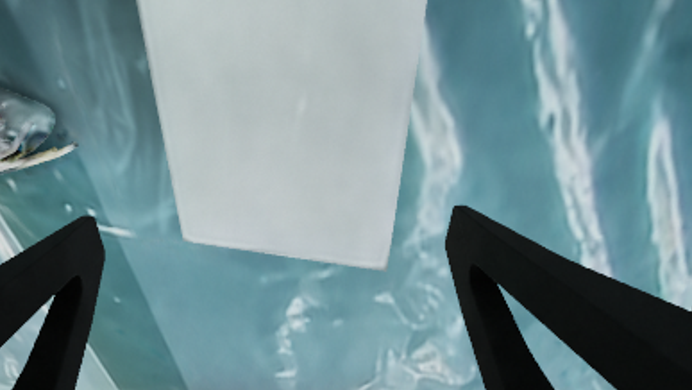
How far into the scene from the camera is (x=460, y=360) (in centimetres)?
30.9

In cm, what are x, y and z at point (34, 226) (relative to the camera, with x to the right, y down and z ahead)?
(-19.6, 2.0, 26.8)

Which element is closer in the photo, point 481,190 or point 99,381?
point 481,190

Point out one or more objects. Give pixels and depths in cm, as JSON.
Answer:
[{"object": "small white card box", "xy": [317, 92], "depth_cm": 14.0}]

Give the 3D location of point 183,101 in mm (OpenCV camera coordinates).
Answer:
(-54, -31, 145)

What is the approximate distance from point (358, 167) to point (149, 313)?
0.744 feet

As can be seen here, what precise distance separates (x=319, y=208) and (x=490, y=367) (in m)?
0.079

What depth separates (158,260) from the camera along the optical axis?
277 mm

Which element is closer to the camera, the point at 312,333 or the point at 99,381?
the point at 312,333

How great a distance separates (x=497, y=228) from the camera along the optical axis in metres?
0.105

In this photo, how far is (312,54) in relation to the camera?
133mm

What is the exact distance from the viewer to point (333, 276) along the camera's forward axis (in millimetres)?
273

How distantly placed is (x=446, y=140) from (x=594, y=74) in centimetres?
6.0

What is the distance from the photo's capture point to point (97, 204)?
253 millimetres

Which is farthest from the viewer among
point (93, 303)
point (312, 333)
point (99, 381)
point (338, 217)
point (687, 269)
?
point (99, 381)

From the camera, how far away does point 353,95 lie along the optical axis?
0.141 meters

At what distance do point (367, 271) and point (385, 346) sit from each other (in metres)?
0.066

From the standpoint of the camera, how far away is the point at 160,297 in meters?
0.299
